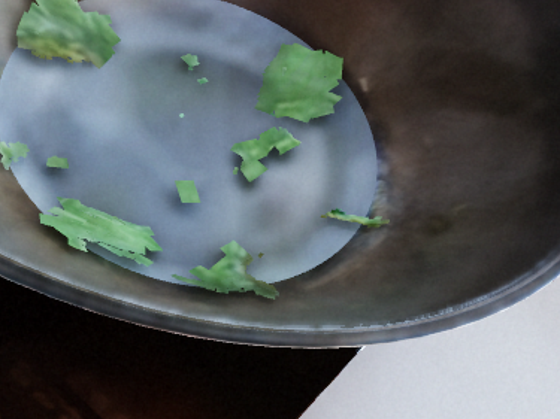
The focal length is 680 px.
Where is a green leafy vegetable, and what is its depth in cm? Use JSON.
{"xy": [300, 64], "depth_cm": 41.4}
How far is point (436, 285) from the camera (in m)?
0.281
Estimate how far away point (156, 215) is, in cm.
34.1
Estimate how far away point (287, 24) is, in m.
0.421
